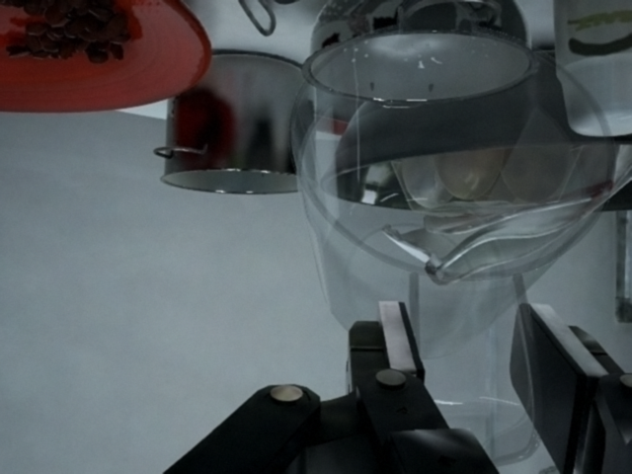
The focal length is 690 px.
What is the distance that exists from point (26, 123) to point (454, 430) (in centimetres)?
56.6

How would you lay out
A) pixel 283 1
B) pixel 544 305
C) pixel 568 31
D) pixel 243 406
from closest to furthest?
1. pixel 243 406
2. pixel 544 305
3. pixel 568 31
4. pixel 283 1

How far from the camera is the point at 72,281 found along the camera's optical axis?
602 mm

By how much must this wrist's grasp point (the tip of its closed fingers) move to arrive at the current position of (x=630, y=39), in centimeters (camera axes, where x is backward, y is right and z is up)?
(-7.6, 7.6, 9.4)

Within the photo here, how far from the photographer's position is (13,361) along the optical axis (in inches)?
22.40

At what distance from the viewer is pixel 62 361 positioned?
593mm

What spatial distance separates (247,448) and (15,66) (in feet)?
1.175

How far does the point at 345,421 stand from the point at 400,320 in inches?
1.50

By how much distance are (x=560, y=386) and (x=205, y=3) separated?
25.4cm

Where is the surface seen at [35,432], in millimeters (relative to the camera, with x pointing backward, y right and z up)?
(-577, -233, -162)

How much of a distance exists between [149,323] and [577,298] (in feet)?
2.363

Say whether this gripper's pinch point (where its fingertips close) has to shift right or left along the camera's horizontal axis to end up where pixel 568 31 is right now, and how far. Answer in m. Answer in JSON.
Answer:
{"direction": "right", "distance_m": 0.059}

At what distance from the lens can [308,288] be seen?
75.8 cm

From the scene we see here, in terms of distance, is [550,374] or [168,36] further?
[168,36]

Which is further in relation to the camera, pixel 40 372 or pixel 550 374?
pixel 40 372

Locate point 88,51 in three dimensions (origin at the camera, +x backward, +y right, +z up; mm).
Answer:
(-359, -118, 96)

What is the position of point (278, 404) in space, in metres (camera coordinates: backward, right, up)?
(-0.114, -0.006, -0.027)

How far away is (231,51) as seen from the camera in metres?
0.389

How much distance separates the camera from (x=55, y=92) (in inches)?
16.12

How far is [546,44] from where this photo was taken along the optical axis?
37.0cm

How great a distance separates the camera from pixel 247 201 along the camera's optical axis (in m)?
0.715

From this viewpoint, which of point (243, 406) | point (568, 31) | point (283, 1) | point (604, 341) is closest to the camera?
point (243, 406)

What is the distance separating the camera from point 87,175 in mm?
614

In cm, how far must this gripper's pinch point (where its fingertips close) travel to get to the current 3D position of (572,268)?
99.0

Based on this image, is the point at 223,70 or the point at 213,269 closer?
the point at 223,70

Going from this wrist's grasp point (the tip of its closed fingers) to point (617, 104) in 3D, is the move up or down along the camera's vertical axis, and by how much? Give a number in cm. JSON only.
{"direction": "up", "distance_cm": 7.2}

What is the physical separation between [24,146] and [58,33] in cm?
27.2
